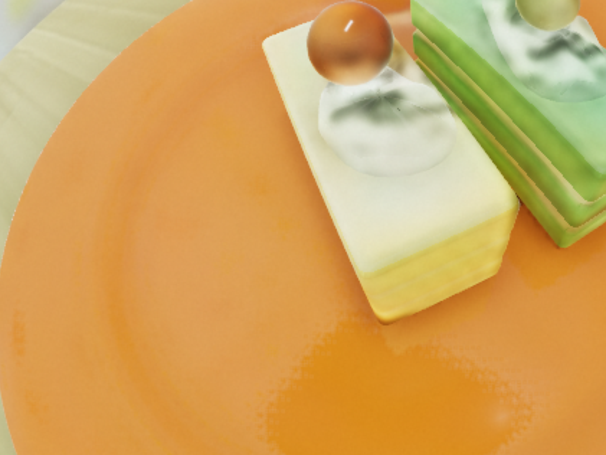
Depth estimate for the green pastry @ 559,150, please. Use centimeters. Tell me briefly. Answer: 6.3 cm.
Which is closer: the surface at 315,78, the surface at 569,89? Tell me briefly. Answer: The surface at 569,89, by the look of it.
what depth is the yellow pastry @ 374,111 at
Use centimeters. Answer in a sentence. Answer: The camera is 6.5 cm from the yellow pastry @ 374,111.
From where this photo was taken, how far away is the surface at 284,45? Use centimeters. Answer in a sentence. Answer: It's roughly 9.0 cm from the lens.
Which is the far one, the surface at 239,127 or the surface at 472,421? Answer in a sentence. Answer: I think the surface at 239,127.
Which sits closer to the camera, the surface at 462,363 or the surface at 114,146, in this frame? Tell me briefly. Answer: The surface at 462,363.
